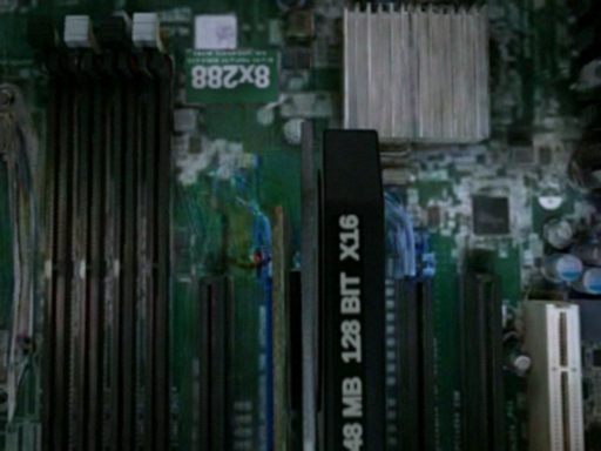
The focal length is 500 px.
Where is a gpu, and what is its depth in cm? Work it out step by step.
Location: (349, 298)
Edge pixels: (272, 286), (384, 285)
Span in the image = √((384 − 272)² + (286 − 285)²) = 112 px
True span ≈ 1.5 cm
Depth = focal length × true span ÷ span in the image = 500 × 1.5 ÷ 112 = 6.7 cm
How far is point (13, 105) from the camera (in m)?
0.16
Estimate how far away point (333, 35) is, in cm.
16.3
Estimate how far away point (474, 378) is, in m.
0.15
